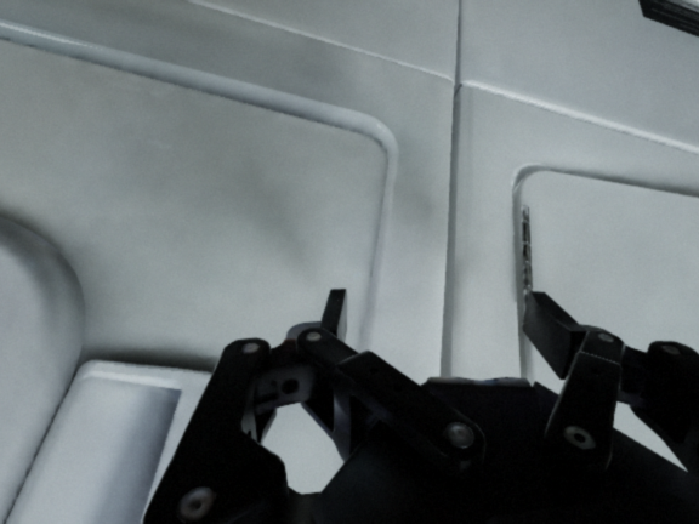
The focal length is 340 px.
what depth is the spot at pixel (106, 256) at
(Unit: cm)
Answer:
18.0
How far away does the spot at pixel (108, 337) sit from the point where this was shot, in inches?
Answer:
6.5
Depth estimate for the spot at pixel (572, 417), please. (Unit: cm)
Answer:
7.2
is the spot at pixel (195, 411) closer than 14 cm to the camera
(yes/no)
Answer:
Yes.
